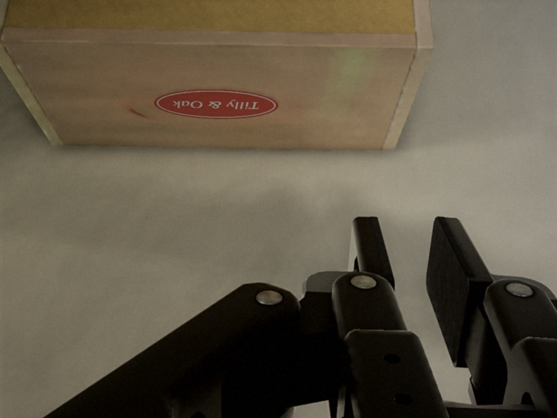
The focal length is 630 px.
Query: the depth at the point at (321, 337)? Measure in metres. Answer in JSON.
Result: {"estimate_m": 0.117}
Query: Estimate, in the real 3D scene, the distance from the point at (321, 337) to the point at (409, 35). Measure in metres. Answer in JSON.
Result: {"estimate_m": 0.102}
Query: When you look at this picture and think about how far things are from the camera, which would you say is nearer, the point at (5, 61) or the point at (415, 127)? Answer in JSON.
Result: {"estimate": "point at (5, 61)"}
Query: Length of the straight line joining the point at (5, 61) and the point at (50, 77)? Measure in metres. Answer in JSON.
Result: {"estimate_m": 0.014}
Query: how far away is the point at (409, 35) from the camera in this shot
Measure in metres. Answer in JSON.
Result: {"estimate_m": 0.180}
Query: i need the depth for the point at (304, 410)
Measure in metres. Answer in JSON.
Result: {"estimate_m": 0.200}
